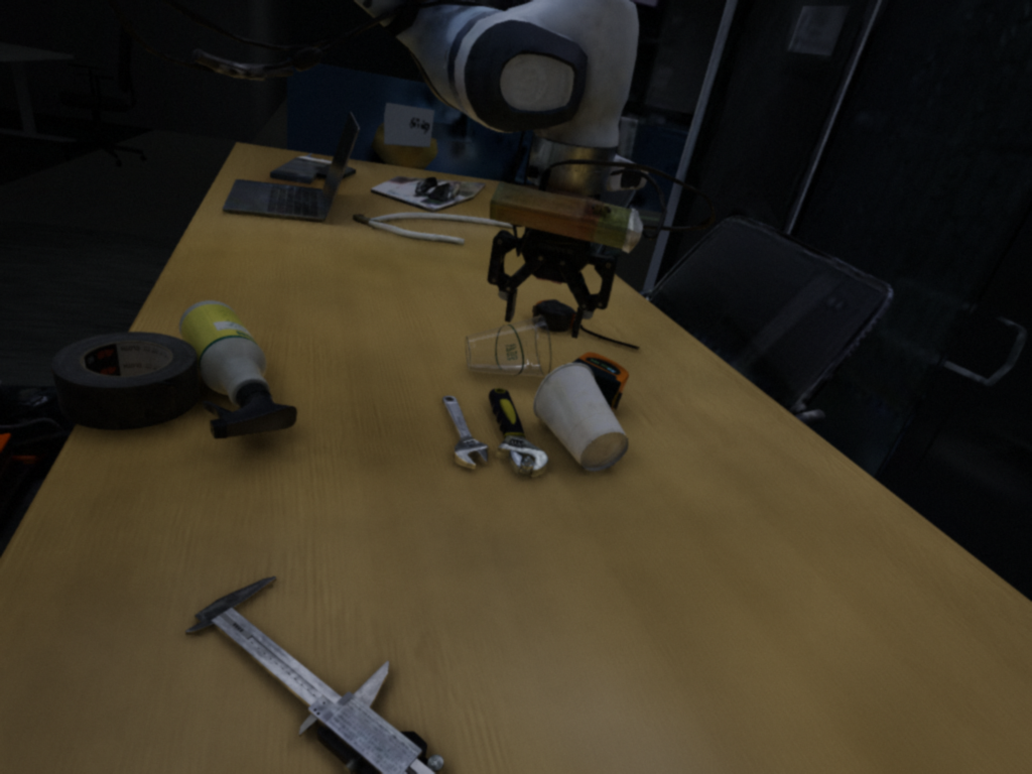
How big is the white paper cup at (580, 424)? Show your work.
Actual size ≈ 12.9 cm
Edge pixels: (551, 371), (604, 469)
Size in the image = √((604 − 551)² + (469 − 371)²) = 111 px
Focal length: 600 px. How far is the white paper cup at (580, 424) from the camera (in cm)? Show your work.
Distance = focal length × actual size / size in the image = 600 × 12.9 / 111 = 69.7 cm
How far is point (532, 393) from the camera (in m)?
0.819
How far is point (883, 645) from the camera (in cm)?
52.2
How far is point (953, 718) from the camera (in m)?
0.467
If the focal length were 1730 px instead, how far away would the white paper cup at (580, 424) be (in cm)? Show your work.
Distance = focal length × actual size / size in the image = 1730 × 12.9 / 111 = 201.1 cm
